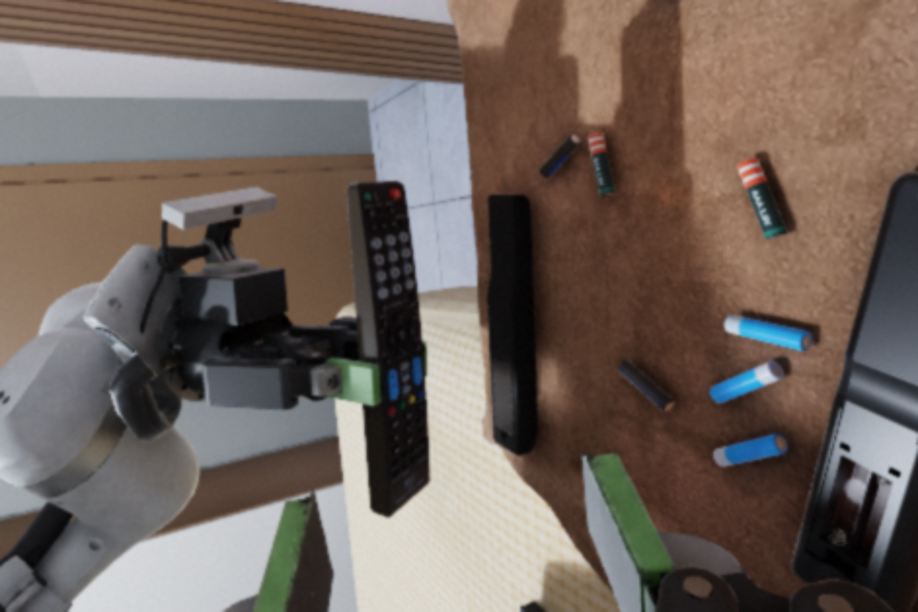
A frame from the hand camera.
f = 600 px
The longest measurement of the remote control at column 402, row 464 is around 20 centimetres.
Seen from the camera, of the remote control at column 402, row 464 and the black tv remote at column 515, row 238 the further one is the black tv remote.
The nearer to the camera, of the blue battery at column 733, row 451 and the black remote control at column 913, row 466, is the black remote control.
